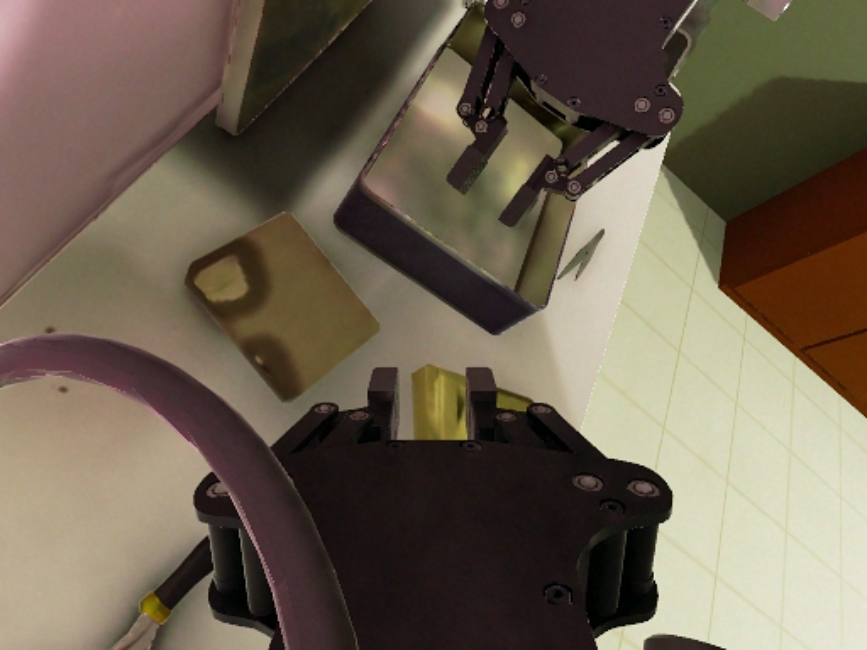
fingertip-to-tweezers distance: 316 mm.
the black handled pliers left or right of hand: Left.
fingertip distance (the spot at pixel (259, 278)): 151 mm.
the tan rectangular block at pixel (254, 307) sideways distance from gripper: Left: 89 mm.
